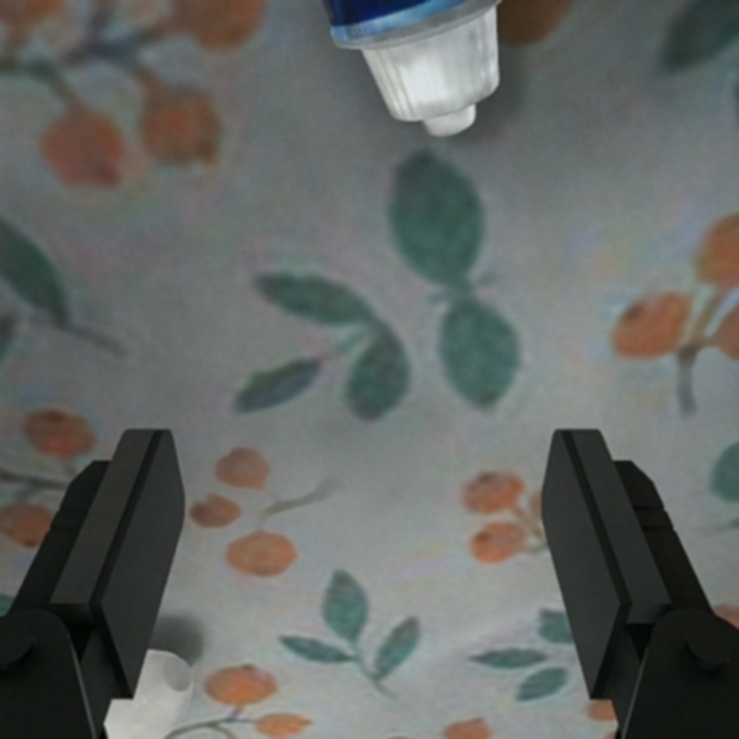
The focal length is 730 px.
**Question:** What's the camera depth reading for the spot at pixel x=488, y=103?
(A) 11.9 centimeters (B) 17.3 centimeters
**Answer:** (B) 17.3 centimeters

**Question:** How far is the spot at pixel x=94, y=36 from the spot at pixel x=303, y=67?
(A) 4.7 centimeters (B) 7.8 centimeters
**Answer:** (A) 4.7 centimeters

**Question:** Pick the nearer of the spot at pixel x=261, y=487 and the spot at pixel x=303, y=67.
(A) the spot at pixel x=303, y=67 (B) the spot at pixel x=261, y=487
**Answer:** (A) the spot at pixel x=303, y=67

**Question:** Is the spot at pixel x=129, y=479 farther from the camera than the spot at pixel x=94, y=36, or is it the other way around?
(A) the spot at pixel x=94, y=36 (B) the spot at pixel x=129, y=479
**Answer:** (A) the spot at pixel x=94, y=36

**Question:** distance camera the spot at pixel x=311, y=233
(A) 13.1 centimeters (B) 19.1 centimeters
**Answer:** (B) 19.1 centimeters

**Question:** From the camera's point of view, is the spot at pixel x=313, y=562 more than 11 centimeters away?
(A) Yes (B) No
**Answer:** (A) Yes

